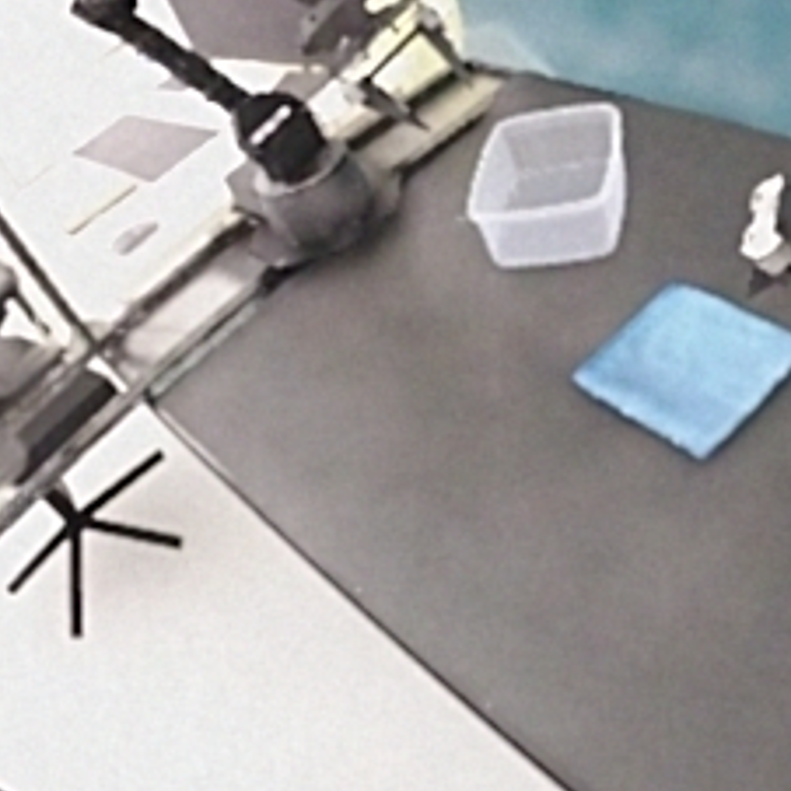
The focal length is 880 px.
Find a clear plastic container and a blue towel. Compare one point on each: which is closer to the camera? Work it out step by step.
Clear plastic container: pixel (551, 176), depth ≈ 101.1 cm
Blue towel: pixel (670, 383), depth ≈ 74.1 cm
Depths: 74.1 < 101.1
Closer to the camera: blue towel
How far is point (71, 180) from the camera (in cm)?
156.2
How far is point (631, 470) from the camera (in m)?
0.71
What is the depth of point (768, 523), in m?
0.63
